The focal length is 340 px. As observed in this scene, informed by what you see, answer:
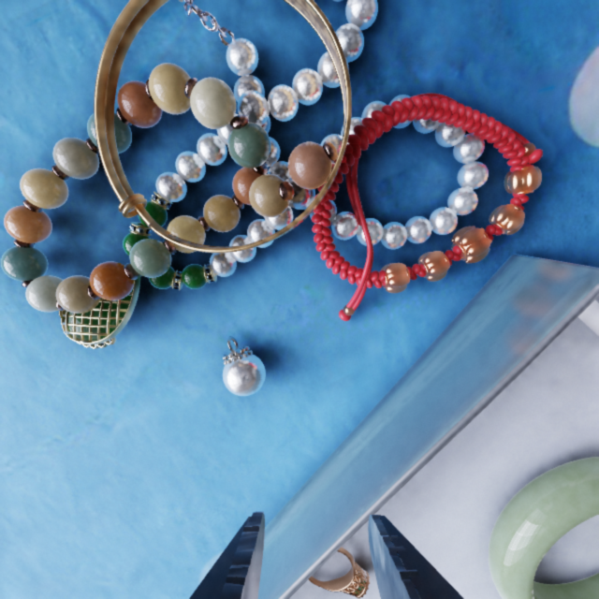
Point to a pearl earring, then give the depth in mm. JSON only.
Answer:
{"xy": [246, 376], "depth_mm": 102}

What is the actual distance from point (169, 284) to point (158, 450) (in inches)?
2.52

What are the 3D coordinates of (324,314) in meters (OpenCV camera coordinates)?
(0.008, 0.005, 0.112)

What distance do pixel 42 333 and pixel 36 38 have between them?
83mm

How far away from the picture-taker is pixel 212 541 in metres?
0.135

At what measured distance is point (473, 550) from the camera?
142mm

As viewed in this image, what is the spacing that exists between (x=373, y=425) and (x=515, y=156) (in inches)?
3.68

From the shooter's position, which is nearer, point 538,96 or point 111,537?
point 538,96

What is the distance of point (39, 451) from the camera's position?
119 mm

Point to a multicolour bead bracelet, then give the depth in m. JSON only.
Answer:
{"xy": [219, 104], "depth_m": 0.074}

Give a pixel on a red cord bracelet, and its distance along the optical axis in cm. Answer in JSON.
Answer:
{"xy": [511, 147], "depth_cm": 9.5}

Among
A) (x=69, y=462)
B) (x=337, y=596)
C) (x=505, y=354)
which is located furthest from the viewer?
(x=337, y=596)

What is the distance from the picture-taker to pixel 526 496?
12.6 cm

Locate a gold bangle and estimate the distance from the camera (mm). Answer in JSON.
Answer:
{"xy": [102, 123], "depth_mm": 81}

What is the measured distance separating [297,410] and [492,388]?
0.064 meters

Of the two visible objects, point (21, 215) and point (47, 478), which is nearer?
point (21, 215)

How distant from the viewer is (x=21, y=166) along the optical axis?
95 mm

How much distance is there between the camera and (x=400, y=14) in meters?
0.090

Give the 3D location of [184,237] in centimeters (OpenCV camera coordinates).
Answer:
(-3.1, -1.7, 9.0)

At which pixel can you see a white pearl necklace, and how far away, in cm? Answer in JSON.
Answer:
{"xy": [248, 98], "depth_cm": 8.2}

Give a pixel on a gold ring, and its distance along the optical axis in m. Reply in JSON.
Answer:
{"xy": [353, 579], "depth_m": 0.133}

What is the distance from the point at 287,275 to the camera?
0.353 feet

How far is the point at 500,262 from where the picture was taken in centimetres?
11.1
